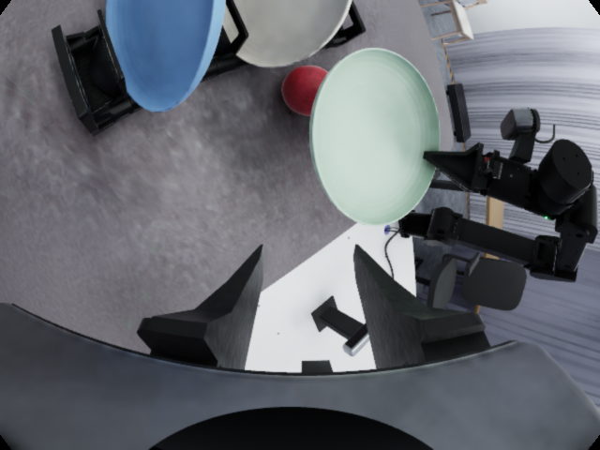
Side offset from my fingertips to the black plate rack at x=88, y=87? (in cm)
left: 24.8
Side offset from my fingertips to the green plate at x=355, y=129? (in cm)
right: 5.5
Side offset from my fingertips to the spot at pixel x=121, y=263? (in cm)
left: 23.0
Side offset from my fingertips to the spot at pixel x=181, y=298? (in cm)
left: 17.1
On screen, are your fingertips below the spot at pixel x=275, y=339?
no
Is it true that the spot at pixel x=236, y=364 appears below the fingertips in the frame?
yes
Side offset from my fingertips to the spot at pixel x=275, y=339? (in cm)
left: 5.1
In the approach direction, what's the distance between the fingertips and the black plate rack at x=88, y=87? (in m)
0.132
